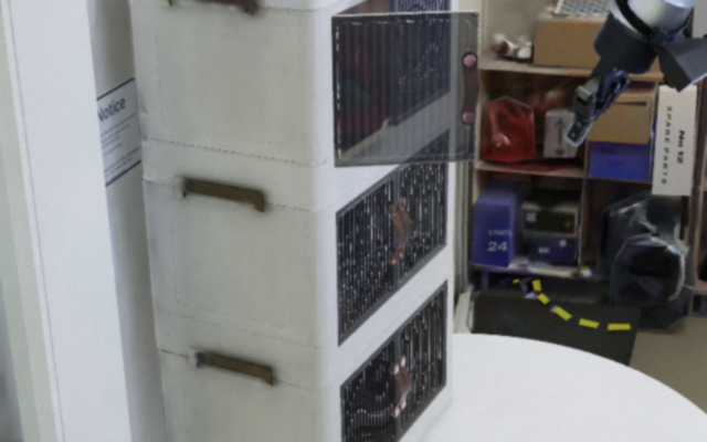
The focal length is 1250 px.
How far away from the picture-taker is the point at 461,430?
2.130 meters

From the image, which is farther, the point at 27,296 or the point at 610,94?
the point at 610,94

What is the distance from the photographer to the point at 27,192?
4.206ft

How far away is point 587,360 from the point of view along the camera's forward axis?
234.5 centimetres

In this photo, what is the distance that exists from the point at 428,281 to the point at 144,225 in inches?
18.49

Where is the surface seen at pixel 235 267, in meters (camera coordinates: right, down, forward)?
(-0.163, 0.065, 1.727)

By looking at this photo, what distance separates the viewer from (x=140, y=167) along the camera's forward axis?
1832 mm

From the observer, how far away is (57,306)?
136.4cm

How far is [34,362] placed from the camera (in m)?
1.359

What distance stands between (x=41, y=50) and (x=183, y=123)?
0.410m

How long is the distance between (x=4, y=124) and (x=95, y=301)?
27.6 centimetres

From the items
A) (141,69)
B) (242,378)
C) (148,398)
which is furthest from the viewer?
(148,398)

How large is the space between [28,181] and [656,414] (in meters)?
1.287

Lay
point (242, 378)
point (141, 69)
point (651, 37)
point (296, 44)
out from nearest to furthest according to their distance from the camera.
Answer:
point (651, 37)
point (296, 44)
point (141, 69)
point (242, 378)

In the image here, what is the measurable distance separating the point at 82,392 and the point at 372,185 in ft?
1.746

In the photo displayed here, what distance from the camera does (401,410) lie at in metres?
1.997

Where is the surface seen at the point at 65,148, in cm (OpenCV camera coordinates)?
(-31.1, -7.8, 134.9)

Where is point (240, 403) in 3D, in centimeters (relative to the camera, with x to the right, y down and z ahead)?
(-16.4, 26.5, 181.4)

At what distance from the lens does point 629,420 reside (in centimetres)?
214.9

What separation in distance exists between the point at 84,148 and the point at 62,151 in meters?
0.049

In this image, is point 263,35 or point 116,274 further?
point 116,274

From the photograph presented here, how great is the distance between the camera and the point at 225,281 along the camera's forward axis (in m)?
1.744
